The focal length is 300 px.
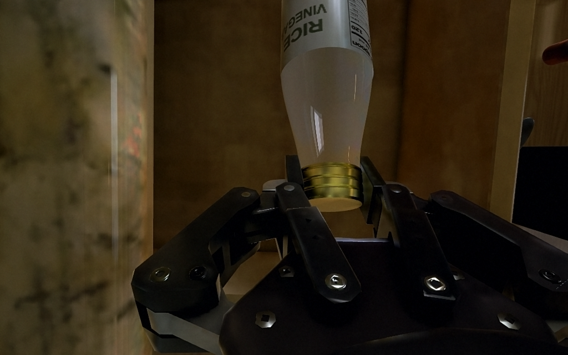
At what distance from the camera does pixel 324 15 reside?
16.0 cm

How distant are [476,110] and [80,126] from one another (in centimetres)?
18.3

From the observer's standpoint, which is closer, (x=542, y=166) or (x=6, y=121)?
(x=6, y=121)

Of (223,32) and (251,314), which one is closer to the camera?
(251,314)

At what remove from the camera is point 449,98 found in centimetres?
18.8

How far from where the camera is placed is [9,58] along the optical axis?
96mm

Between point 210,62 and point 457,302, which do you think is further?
point 210,62

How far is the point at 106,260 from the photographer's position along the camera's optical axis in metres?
0.104

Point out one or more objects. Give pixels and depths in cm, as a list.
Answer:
- clear vinegar bottle (337,95): 15.1 cm

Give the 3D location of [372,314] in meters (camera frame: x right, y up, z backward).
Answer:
(0.022, -0.035, -0.075)

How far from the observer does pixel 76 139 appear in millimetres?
98

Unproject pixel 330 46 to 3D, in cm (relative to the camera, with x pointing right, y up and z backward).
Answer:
(2.4, 6.7, -15.3)

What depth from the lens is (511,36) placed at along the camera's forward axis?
0.142m

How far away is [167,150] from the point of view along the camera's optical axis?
264 mm

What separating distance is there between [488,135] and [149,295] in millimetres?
165

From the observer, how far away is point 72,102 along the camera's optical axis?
9.7cm

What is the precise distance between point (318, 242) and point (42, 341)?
0.340ft

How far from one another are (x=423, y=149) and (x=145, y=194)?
0.618ft
